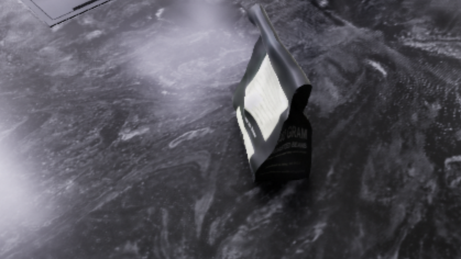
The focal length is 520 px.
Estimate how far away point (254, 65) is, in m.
0.567
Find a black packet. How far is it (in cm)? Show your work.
Position in the image: (265, 98)
Endpoints: (272, 24), (272, 180)
Apparent span = 180 - 24 = 156 px
Physical span ≈ 16.3 cm
Distance = focal length · physical span / apparent span = 520 · 16.3 / 156 = 54.3 cm
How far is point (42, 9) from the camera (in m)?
0.831
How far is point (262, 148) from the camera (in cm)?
52.6
